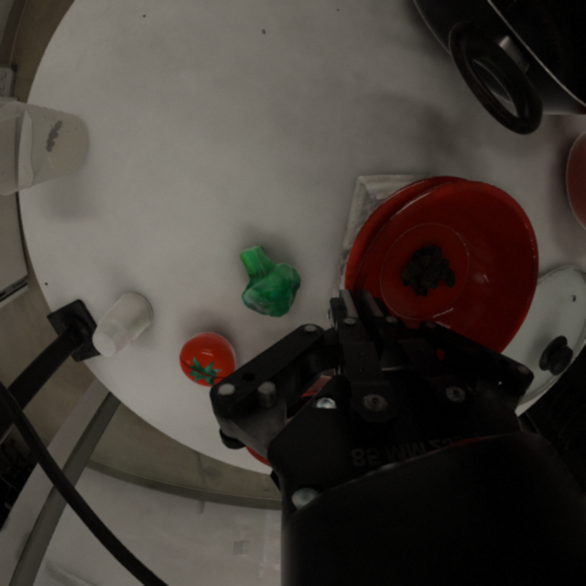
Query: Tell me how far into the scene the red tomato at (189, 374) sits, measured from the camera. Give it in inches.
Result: ~10.4 inches
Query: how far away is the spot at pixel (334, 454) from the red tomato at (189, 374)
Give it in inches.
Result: ~9.2 inches
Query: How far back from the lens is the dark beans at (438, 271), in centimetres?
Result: ~21.2 centimetres
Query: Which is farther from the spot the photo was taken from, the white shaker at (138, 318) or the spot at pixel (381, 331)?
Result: the white shaker at (138, 318)
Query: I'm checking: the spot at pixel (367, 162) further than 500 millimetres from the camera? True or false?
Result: false
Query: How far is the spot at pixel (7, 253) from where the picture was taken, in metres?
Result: ~0.869 metres
